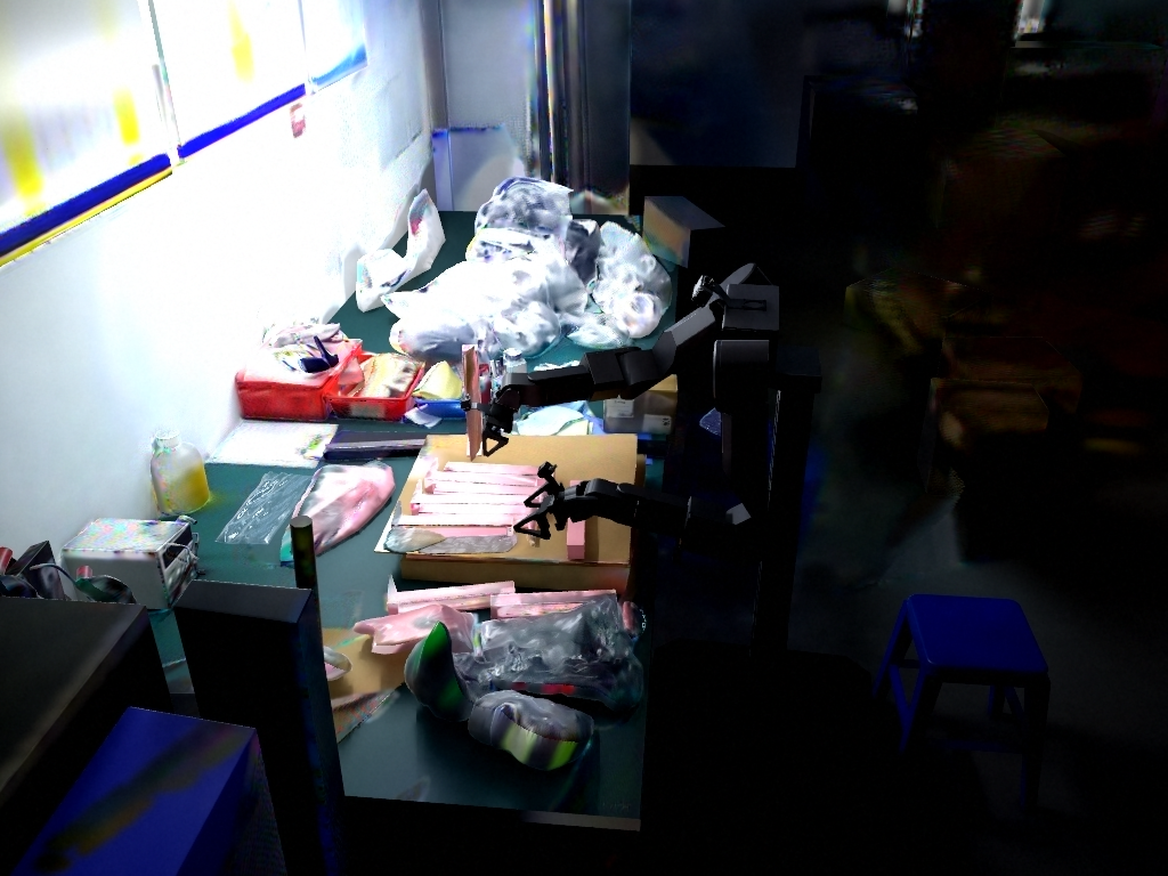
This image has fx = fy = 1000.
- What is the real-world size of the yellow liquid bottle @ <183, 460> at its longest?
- 22 cm.
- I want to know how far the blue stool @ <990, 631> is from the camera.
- 261 cm.
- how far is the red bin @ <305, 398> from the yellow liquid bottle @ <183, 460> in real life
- 52 cm.
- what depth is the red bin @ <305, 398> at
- 297 cm.
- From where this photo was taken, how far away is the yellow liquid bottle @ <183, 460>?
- 251 cm.
